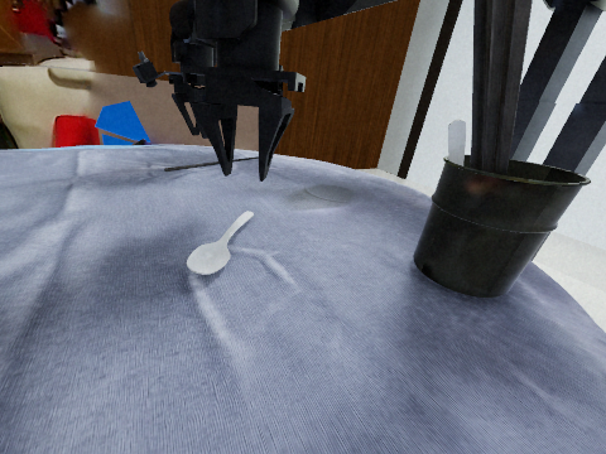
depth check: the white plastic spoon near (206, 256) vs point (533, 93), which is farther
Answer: point (533, 93)
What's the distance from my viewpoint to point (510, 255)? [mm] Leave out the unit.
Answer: 219
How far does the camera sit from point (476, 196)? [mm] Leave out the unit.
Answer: 211
